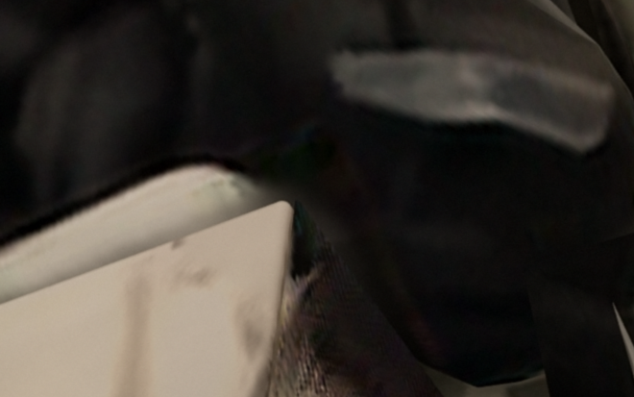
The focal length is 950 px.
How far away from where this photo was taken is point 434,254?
1.697ft

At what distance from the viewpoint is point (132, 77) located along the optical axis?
0.568 m

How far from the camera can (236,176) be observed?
21.81 inches

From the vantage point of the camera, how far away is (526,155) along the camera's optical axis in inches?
19.90

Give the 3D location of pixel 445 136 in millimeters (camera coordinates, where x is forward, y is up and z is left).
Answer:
(513, 33, -69)

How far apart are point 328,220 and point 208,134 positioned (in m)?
0.094

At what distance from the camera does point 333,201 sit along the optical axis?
53.1 cm

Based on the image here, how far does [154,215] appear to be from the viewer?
563 mm

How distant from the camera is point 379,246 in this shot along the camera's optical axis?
524mm

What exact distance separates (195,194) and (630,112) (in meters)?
0.247

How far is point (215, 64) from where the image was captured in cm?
56.5

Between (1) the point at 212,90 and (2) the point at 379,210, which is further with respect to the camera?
(1) the point at 212,90

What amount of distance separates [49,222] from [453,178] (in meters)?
0.242

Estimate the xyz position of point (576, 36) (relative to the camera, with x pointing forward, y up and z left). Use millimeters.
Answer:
(510, 86, -137)

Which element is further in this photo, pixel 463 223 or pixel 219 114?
pixel 219 114

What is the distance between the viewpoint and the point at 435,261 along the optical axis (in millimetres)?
518

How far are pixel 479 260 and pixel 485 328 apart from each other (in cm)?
4.0

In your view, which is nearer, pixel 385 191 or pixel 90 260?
pixel 385 191

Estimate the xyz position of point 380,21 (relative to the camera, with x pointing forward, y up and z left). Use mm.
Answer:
(511, 95, -34)

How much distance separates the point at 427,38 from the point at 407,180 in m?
0.076

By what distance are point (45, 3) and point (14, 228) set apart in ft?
0.501
